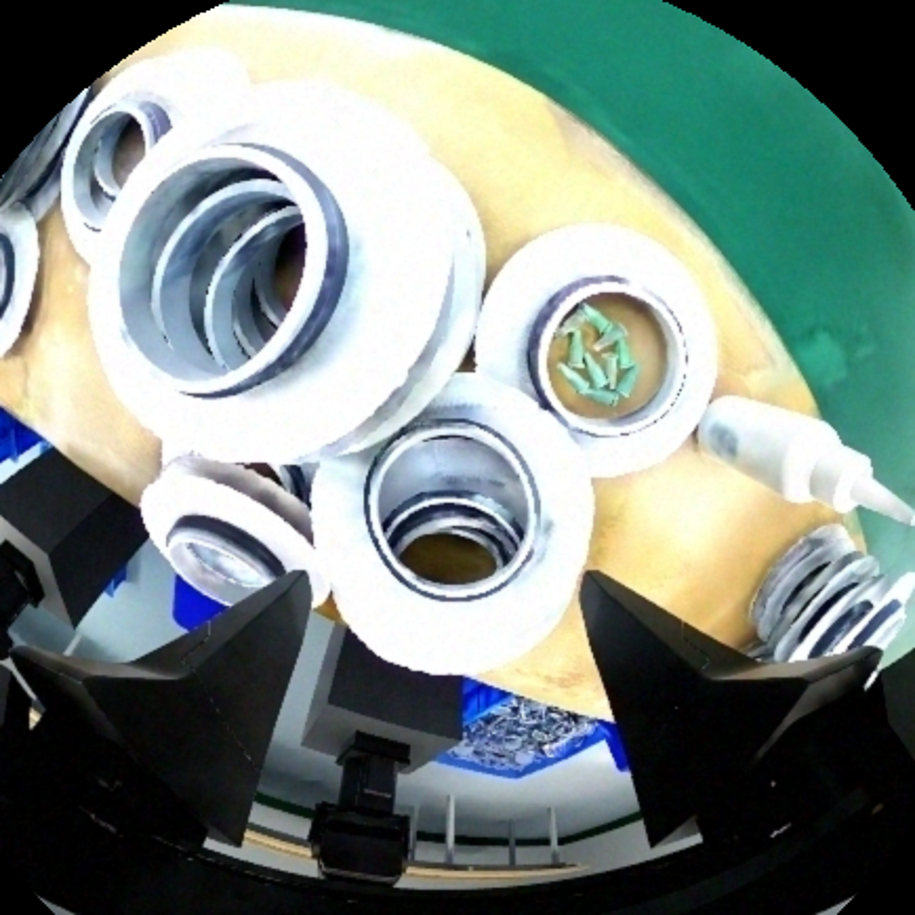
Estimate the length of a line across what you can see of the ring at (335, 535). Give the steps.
Real size ≈ 11.2 cm
Edges: (343, 597), (578, 444)
Apparent size = √((578 - 343)² + (597 - 444)²) = 280 px
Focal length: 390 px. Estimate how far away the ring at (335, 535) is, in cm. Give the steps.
Distance from the camera = focal length × real size / apparent size = 390 × 11.2 / 280 = 15.6 cm
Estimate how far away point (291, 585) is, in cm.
9.1
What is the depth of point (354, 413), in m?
0.09
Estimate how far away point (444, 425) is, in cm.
13.4
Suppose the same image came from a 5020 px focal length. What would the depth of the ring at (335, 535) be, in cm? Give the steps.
Distance from the camera = focal length × real size / apparent size = 5020 × 11.2 / 280 = 200.8 cm
